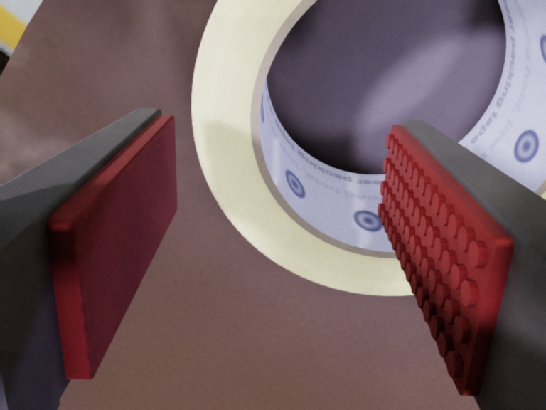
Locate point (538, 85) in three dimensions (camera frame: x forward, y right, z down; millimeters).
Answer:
(141, 73, -33)

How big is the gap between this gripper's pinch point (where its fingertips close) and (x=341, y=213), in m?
0.051

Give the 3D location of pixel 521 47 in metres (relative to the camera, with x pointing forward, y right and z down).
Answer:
(0.148, 0.072, -0.046)

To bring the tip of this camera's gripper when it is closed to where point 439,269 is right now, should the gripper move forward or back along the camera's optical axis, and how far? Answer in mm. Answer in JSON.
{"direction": "back", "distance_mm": 37}

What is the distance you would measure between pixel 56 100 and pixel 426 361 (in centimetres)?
18.8

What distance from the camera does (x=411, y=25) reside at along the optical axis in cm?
15.8

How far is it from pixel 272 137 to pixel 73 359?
103mm

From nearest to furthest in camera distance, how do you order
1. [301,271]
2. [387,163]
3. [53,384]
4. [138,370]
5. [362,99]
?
[53,384] < [387,163] < [301,271] < [362,99] < [138,370]

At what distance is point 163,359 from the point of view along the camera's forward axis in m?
0.237

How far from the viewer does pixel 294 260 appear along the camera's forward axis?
0.146 m

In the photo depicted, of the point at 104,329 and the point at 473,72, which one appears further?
the point at 473,72

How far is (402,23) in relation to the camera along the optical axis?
0.158 m

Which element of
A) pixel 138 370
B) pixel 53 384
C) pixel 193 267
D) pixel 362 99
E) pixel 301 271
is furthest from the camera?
pixel 138 370

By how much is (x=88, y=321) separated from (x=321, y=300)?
164 millimetres

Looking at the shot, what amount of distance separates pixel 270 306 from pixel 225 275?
2.5cm

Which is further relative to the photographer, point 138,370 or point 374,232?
point 138,370

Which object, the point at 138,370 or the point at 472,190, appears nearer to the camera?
the point at 472,190

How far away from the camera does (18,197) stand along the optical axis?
0.190ft

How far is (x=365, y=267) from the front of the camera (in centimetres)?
14.7

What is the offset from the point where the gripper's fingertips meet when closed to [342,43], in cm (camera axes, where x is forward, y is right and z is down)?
(5.1, 2.1, -4.3)

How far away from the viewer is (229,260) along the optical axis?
20.6 centimetres

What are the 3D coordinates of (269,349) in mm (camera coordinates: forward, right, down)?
(232, -2, 65)

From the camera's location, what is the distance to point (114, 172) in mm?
70

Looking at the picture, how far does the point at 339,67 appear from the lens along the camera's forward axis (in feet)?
0.543

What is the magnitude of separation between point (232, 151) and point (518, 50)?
91 mm

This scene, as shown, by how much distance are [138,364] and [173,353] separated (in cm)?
1.9

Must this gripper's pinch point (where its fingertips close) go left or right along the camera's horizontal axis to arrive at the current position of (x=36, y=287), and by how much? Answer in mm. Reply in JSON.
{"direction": "left", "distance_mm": 26}
